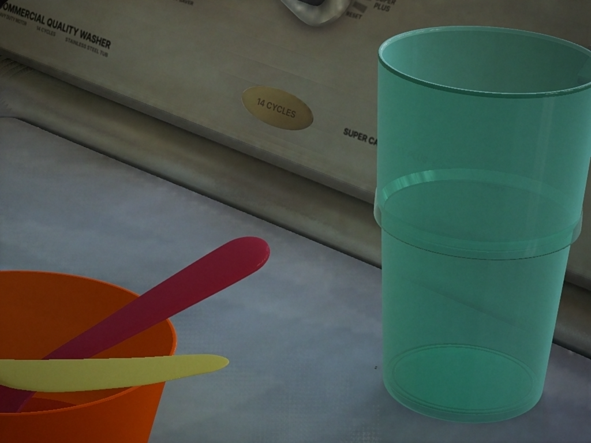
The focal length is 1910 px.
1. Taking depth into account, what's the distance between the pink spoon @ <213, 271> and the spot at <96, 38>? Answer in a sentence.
Measured in 3D, the distance from the pink spoon @ <213, 271> to the spot at <96, 38> is 0.360 m.
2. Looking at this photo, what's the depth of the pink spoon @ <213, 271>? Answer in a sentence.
From where the picture was taken, the pink spoon @ <213, 271> is about 0.712 m away.
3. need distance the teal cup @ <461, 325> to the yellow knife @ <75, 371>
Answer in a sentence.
From the teal cup @ <461, 325> to the yellow knife @ <75, 371> it is 0.155 m.
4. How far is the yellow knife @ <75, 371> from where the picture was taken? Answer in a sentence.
Measured from the camera, the yellow knife @ <75, 371> is 0.660 m away.
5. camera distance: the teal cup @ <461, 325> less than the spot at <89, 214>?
Yep
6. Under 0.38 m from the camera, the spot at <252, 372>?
Nope
